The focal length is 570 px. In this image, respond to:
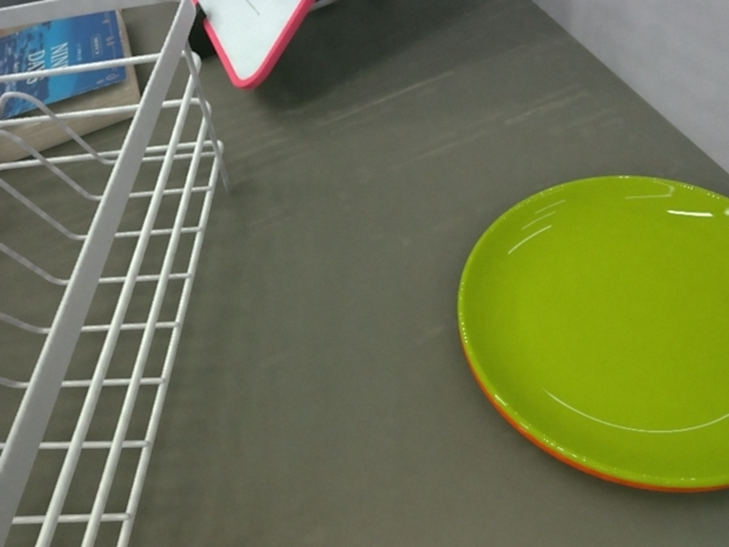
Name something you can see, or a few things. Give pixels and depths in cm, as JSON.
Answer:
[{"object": "white wire dish rack", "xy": [33, 432], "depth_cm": 15.5}]

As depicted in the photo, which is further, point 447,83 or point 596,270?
point 447,83

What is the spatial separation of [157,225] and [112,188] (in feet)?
0.52

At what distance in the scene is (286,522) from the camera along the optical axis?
0.24 metres

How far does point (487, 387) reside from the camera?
232 millimetres

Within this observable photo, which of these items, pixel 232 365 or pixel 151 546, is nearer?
pixel 151 546

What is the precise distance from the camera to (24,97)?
296mm

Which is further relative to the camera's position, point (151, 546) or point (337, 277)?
point (337, 277)

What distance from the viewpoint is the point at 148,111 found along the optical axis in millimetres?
230

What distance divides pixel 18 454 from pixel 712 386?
0.807ft

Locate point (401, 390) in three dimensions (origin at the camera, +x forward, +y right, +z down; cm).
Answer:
(26.4, 1.7, 5.5)

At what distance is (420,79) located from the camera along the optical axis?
0.40 m

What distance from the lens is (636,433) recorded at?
8.78 inches

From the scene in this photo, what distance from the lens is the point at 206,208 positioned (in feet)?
1.05

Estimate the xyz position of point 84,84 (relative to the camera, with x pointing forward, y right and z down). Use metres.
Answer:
(0.409, -0.203, -0.136)

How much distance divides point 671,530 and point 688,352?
0.07 m

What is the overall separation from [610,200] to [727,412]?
11.2 cm

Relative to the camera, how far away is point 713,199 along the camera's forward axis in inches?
10.52
